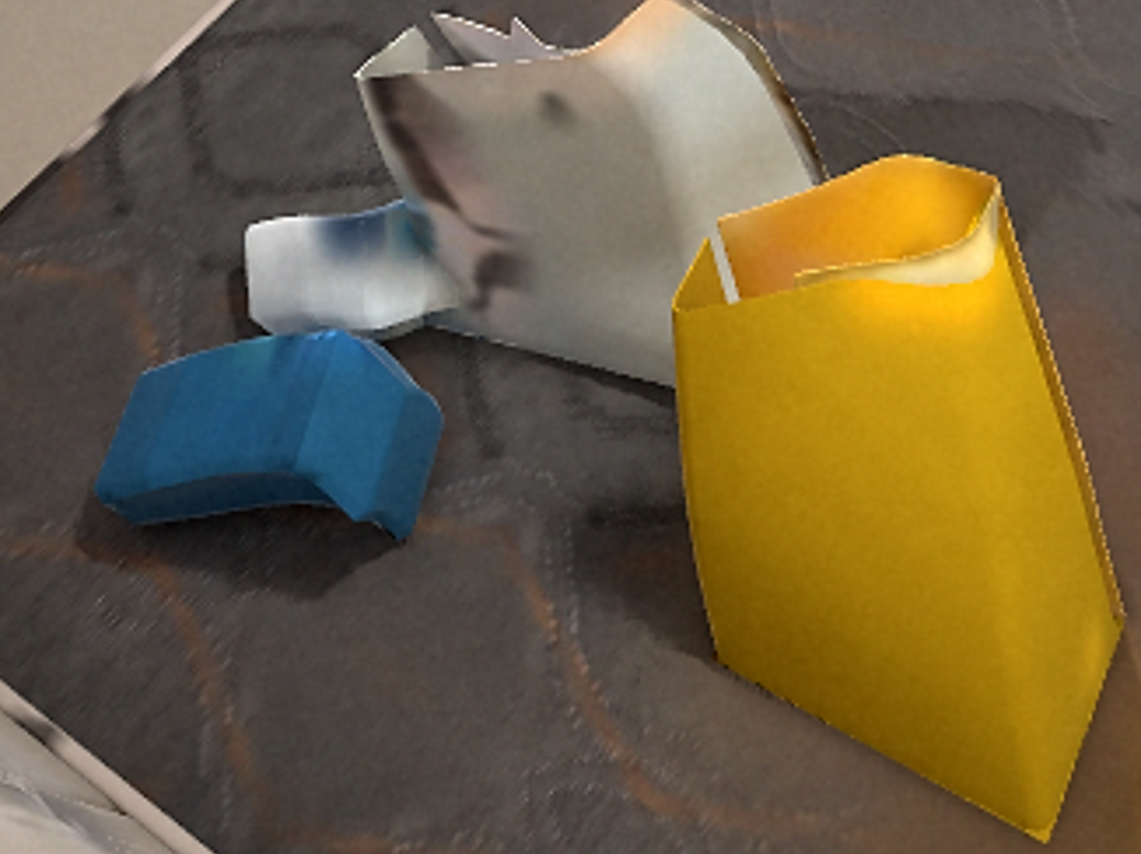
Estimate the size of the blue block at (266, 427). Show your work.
Physical span ≈ 23.8 cm
Endpoints: (119, 420), (440, 437)
Apparent span = sqrt((440 - 119)^2 + (437 - 420)^2) = 321 px
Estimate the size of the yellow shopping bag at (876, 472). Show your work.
Physical span ≈ 43.2 cm
Endpoints: (806, 189), (957, 793)
Apparent span = sqrt((957 - 806)^2 + (793 - 189)^2) = 623 px
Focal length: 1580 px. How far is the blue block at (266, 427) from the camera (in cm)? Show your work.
Depth = focal length * physical span / apparent span = 1580 * 23.8 / 321 = 117.1 cm
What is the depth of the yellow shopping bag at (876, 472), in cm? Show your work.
Depth = focal length * physical span / apparent span = 1580 * 43.2 / 623 = 109.6 cm
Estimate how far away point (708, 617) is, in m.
1.132
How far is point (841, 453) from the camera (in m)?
1.041
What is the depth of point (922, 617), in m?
1.059
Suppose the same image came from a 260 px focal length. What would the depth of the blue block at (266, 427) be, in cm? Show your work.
Depth = focal length * physical span / apparent span = 260 * 23.8 / 321 = 19.3 cm
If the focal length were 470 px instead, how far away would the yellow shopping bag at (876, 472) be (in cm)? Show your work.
Depth = focal length * physical span / apparent span = 470 * 43.2 / 623 = 32.6 cm
